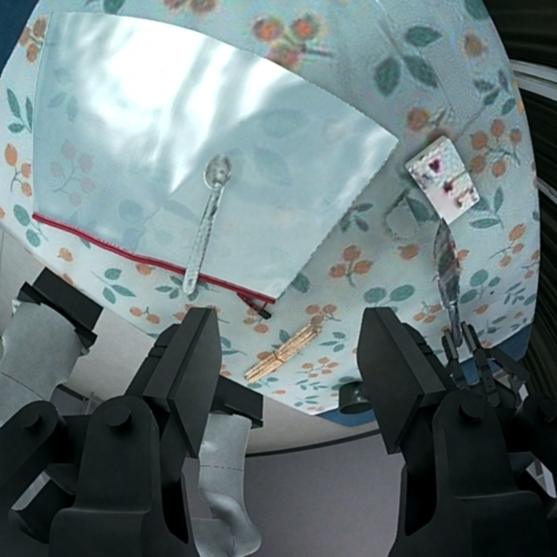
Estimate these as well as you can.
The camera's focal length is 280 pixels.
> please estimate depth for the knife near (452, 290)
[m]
~0.227 meters
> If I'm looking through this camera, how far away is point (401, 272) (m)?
~0.312 meters
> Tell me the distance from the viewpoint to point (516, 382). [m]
~0.206 meters
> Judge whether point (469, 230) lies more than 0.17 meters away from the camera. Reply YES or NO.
YES
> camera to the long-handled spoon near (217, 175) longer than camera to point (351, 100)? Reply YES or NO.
YES
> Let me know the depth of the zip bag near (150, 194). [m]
~0.239 meters
